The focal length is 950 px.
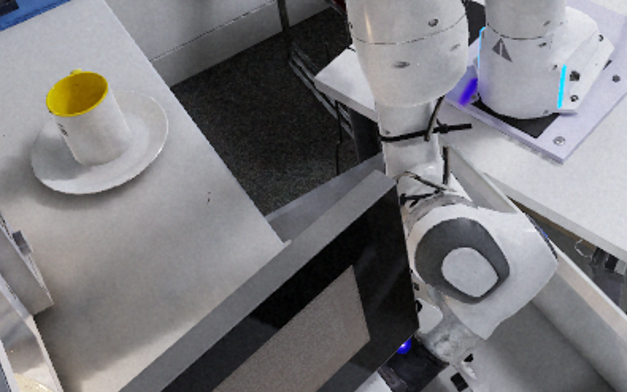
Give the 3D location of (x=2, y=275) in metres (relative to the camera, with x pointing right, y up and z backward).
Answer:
(-0.340, -0.087, -1.047)

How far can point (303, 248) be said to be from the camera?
79.6 centimetres

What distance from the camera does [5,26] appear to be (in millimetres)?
1504

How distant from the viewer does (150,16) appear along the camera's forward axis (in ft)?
8.389

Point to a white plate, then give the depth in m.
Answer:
(140,107), 1.314 m

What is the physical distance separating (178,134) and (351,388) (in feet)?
1.576

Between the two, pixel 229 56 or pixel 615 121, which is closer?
pixel 615 121

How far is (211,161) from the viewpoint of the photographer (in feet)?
4.067

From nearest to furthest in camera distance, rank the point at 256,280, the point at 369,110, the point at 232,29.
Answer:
the point at 256,280
the point at 369,110
the point at 232,29

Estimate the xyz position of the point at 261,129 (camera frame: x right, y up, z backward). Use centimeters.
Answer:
(-14.0, 17.9, -255.4)

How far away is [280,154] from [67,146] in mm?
1212

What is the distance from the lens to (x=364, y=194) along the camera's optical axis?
823 mm

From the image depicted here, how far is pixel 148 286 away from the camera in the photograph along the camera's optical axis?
3.689ft

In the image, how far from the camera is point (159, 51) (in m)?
2.643

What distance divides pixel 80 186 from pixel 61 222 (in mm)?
55

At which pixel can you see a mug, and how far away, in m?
(97, 119), 1.208 m

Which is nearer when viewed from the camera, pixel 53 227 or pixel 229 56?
pixel 53 227

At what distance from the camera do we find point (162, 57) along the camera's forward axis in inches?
104.36

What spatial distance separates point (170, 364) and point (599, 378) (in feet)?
2.069
